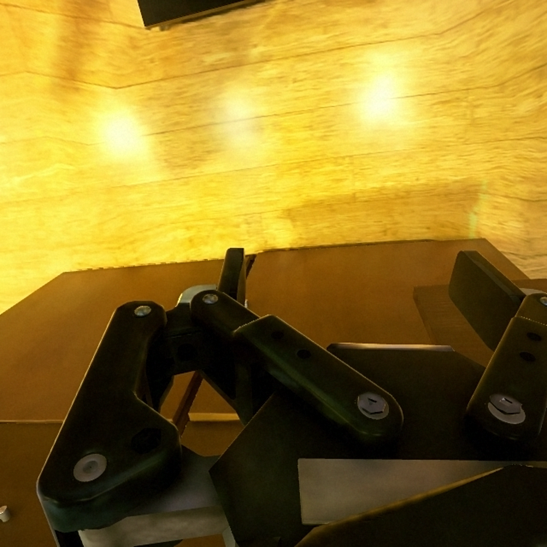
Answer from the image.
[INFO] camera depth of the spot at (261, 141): 113 cm
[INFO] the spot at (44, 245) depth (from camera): 138 cm
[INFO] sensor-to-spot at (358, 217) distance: 119 cm
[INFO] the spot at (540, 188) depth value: 109 cm
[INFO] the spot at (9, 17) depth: 107 cm
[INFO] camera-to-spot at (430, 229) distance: 118 cm
